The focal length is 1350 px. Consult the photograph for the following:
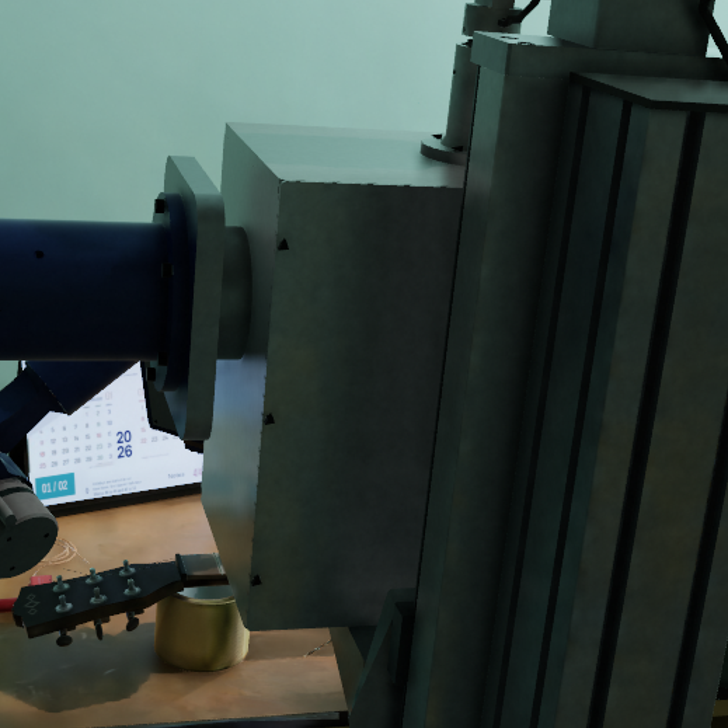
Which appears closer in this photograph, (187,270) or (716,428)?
(716,428)

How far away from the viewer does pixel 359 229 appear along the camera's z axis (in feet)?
2.360

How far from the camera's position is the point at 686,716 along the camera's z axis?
0.630 metres

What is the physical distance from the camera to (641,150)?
0.530 meters

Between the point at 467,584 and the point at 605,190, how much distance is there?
21.7cm

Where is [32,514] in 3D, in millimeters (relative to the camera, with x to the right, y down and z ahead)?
(-243, 109, 991)

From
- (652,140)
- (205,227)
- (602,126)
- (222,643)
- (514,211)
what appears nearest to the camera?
(652,140)

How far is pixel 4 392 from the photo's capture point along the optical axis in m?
1.066

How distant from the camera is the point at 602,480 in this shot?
22.63 inches

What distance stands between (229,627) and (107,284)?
0.637 metres

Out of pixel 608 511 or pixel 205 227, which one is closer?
pixel 608 511

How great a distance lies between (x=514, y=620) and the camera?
0.666 meters

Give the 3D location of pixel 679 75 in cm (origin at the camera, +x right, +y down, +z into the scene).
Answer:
(14.2, -13.1, 60.8)

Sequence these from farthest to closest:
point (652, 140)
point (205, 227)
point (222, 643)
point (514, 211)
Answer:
point (222, 643)
point (205, 227)
point (514, 211)
point (652, 140)

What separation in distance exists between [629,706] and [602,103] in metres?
0.270

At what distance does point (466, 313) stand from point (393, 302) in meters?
0.110

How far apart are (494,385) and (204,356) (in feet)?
0.597

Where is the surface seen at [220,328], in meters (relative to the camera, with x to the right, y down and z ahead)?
(-0.082, -0.020, 0.773)

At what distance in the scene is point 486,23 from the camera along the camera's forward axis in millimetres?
778

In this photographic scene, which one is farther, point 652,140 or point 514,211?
point 514,211

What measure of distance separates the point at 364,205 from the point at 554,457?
185mm

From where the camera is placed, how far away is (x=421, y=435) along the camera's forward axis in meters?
0.771

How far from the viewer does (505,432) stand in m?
0.648
